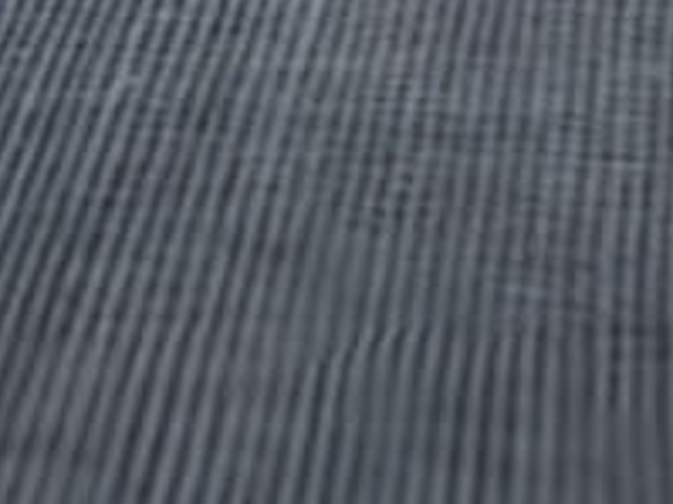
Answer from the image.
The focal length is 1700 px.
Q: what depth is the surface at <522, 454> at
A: 0.194 m
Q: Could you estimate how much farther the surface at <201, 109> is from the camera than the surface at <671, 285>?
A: 0.033 m
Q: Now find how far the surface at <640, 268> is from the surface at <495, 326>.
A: 0.020 m
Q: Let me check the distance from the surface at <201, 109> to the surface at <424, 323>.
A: 0.051 m
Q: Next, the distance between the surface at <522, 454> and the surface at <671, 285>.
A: 0.030 m
